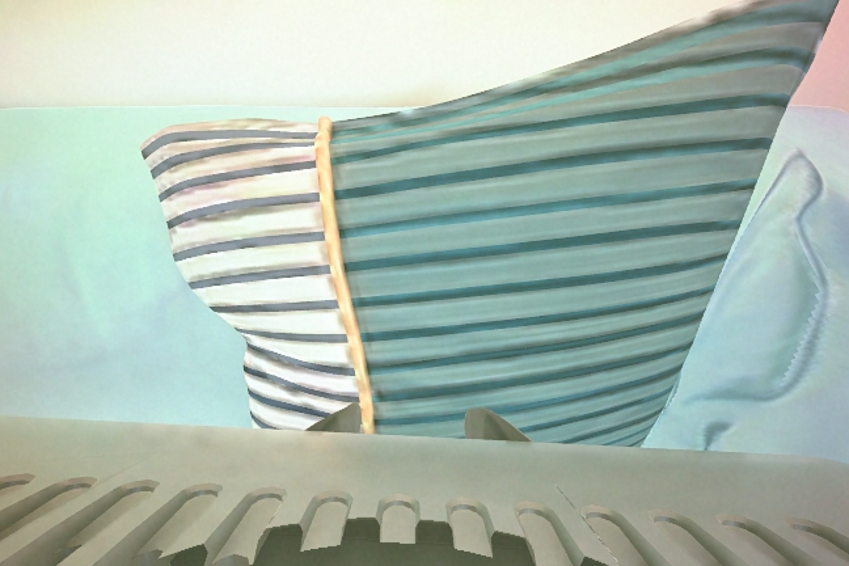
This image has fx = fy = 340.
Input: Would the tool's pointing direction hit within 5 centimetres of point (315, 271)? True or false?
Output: False
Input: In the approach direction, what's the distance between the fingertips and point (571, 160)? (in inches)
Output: Roughly 1.9 inches.
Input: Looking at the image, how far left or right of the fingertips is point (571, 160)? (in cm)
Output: 10.1 centimetres to the right.
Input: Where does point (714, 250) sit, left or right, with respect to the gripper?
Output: Right!
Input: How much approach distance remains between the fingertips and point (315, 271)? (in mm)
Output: Still 80 millimetres.
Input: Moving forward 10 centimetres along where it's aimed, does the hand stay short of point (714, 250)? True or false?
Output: False
